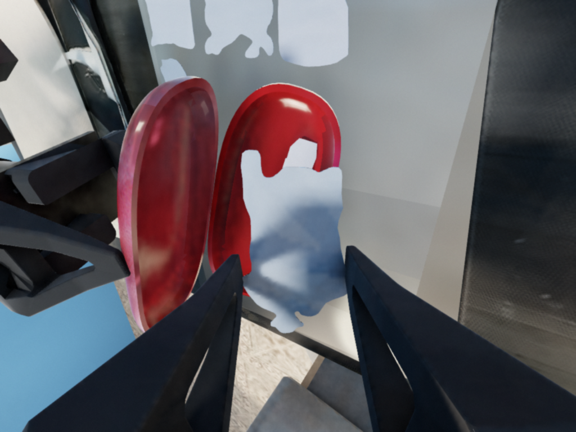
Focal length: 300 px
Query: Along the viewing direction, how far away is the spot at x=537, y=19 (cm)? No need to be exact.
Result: 12cm.
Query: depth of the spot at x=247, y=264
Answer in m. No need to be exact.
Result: 0.25m.
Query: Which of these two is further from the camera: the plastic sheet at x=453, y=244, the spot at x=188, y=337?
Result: The plastic sheet at x=453, y=244.
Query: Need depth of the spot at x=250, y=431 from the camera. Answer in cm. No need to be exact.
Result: 32cm.
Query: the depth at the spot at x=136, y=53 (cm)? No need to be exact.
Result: 24cm.
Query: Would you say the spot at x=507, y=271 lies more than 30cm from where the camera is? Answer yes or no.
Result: No.
